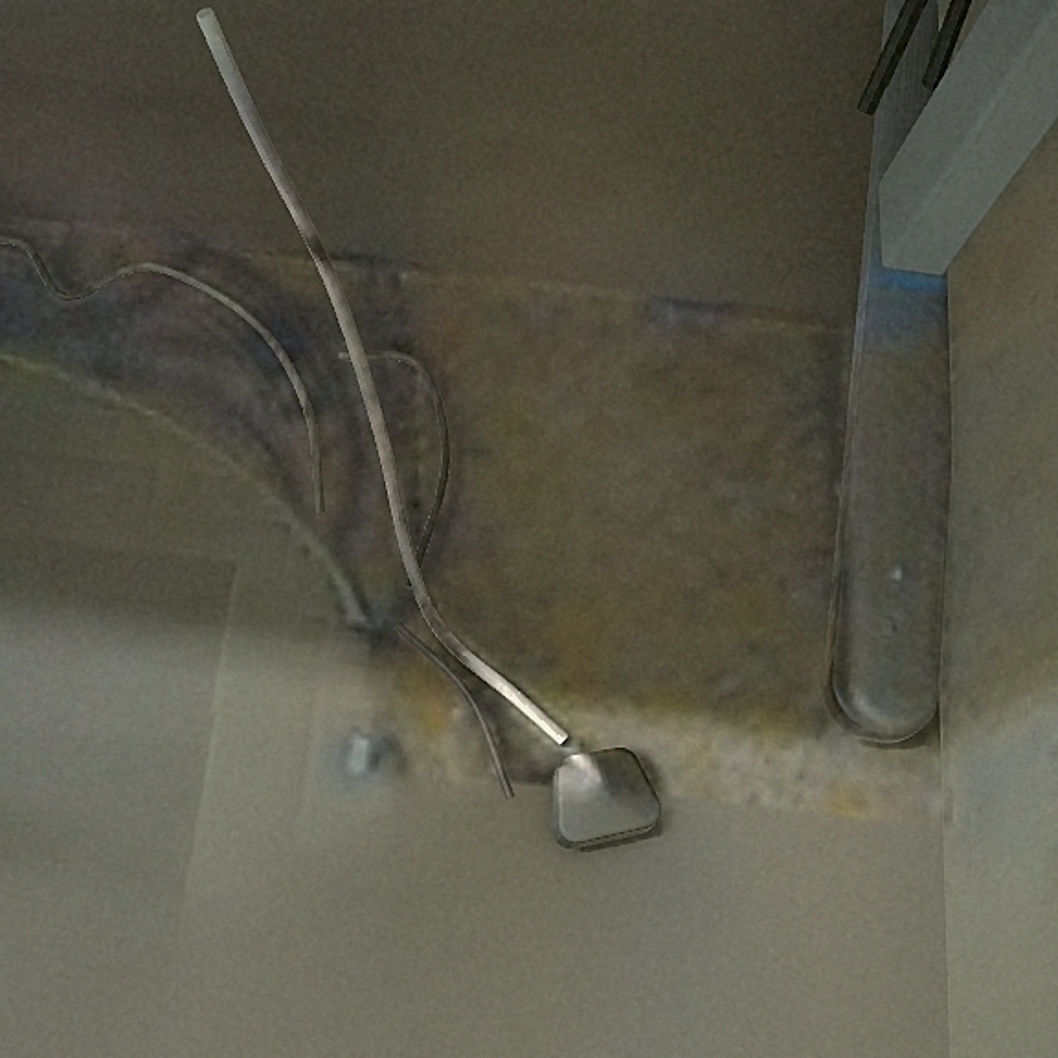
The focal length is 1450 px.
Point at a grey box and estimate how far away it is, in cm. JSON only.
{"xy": [607, 805], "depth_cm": 91.2}
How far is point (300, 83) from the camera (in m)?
1.144
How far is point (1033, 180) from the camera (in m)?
0.961
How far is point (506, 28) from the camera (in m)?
1.187
